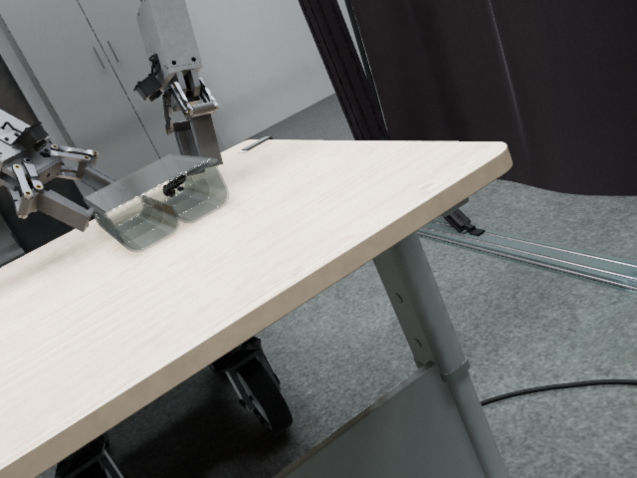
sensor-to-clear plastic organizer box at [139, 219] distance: 63.2 cm
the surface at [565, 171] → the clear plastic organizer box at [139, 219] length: 150.3 cm
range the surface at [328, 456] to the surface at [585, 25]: 138.1 cm
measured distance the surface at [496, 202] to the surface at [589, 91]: 45.9 cm
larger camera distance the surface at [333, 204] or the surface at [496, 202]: The surface at [496, 202]
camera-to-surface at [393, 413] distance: 67.6 cm
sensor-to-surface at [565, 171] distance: 183.1 cm
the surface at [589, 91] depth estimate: 166.3 cm
